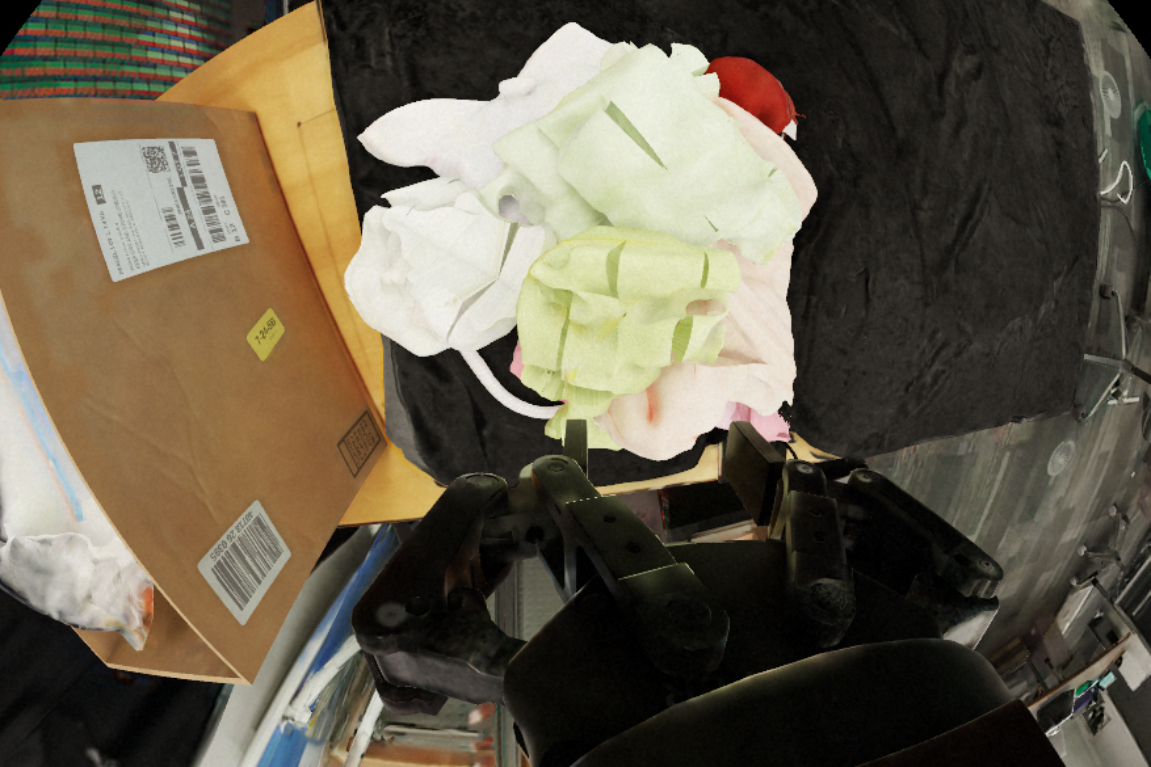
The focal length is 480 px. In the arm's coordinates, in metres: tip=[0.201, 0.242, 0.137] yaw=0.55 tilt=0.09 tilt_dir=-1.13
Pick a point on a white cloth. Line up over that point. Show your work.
White cloth: pixel (452, 255)
Where the gripper would land: (628, 349)
Offset right in the image ≈ -0.118 m
Offset up in the image ≈ 0.049 m
Image right, in the arm's axes = (cos(yaw), sin(yaw)) = (cos(0.55), sin(0.55)) = (0.853, 0.523)
Image up, in the arm's axes = (-sin(yaw), cos(yaw)) = (-0.523, 0.853)
Move = offset right × image right + offset up × image up = -0.118 × (0.853, 0.523) + 0.049 × (-0.523, 0.853) = (-0.126, -0.020) m
Goal = tip + move = (0.201, 0.242) + (-0.126, -0.020) = (0.075, 0.222) m
Distance to move = √((-0.126)² + (-0.020)²) = 0.128 m
Lined up already (within 0.02 m)? 0.128 ≥ 0.02, so no
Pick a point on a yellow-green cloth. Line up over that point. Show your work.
Yellow-green cloth: pixel (584, 294)
Where the gripper would land: (628, 349)
Offset right in the image ≈ -0.025 m
Offset up in the image ≈ 0.036 m
Image right, in the arm's axes = (cos(yaw), sin(yaw)) = (cos(0.55), sin(0.55)) = (0.853, 0.523)
Image up, in the arm's axes = (-sin(yaw), cos(yaw)) = (-0.523, 0.853)
Move = offset right × image right + offset up × image up = -0.025 × (0.853, 0.523) + 0.036 × (-0.523, 0.853) = (-0.040, 0.018) m
Goal = tip + move = (0.201, 0.242) + (-0.040, 0.018) = (0.161, 0.260) m
Distance to move = √((-0.040)² + 0.018²) = 0.044 m
Lined up already (within 0.02 m)? 0.044 ≥ 0.02, so no
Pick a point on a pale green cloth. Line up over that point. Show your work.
Pale green cloth: pixel (592, 159)
Where the gripper would land: (628, 349)
Offset right in the image ≈ -0.019 m
Offset up in the image ≈ 0.108 m
Image right, in the arm's axes = (cos(yaw), sin(yaw)) = (cos(0.55), sin(0.55)) = (0.853, 0.523)
Image up, in the arm's axes = (-sin(yaw), cos(yaw)) = (-0.523, 0.853)
Move = offset right × image right + offset up × image up = -0.019 × (0.853, 0.523) + 0.108 × (-0.523, 0.853) = (-0.073, 0.082) m
Goal = tip + move = (0.201, 0.242) + (-0.073, 0.082) = (0.128, 0.324) m
Distance to move = √((-0.073)² + 0.082²) = 0.110 m
Lined up already (within 0.02 m)? 0.110 ≥ 0.02, so no
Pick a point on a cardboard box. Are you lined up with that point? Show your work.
Cardboard box: pixel (252, 393)
Where the gripper would land: (628, 349)
Offset right in the image ≈ -0.272 m
Offset up in the image ≈ -0.028 m
Image right, in the arm's axes = (cos(yaw), sin(yaw)) = (cos(0.55), sin(0.55)) = (0.853, 0.523)
Image up, in the arm's axes = (-sin(yaw), cos(yaw)) = (-0.523, 0.853)
Move = offset right × image right + offset up × image up = -0.272 × (0.853, 0.523) + (-0.028) × (-0.523, 0.853) = (-0.217, -0.166) m
Goal = tip + move = (0.201, 0.242) + (-0.217, -0.166) = (-0.016, 0.076) m
Distance to move = √((-0.217)² + (-0.166)²) = 0.273 m
Lined up (within 0.02 m)? 0.273 ≥ 0.02, so no
